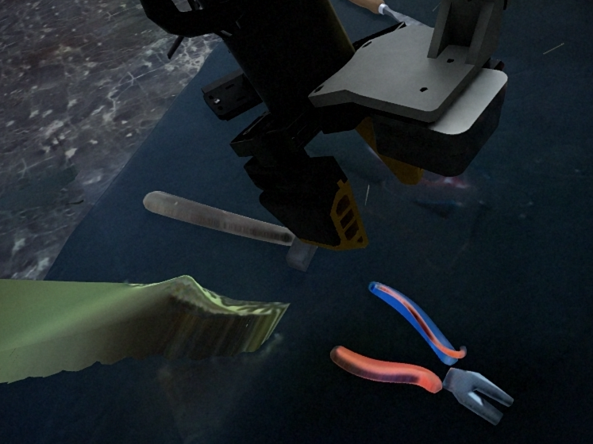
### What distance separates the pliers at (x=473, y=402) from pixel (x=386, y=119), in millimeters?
Approx. 275mm

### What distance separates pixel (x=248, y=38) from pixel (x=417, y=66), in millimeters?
Approx. 80mm

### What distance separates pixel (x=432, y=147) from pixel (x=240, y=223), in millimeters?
Approx. 322mm

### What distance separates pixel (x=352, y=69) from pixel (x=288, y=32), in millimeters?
Approx. 34mm

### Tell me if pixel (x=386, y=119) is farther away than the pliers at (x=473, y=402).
No

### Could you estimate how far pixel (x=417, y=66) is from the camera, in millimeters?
Approx. 154mm

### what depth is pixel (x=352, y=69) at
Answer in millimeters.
Approx. 175mm

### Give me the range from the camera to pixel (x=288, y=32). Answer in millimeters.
Approx. 176mm

